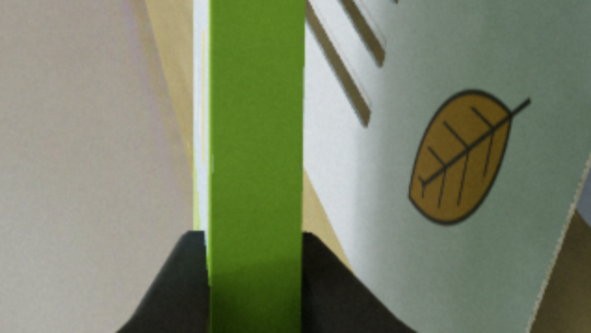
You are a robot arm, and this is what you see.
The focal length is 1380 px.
Operator: Pixel <218, 116> — depth in metres? Use a full sentence.
Robot: Pixel <218, 116> has a depth from the camera of 0.140 m.
Operator: How far into the scene is pixel <439, 324>, counting from the camera in metres? Use a full sentence.
Robot: In this image, the depth of pixel <439, 324> is roughly 0.269 m.
Operator: whats closer to the camera pixel <223, 142> or pixel <560, 131>
Use a full sentence.
Robot: Between pixel <223, 142> and pixel <560, 131>, the one that comes first in depth is pixel <223, 142>.
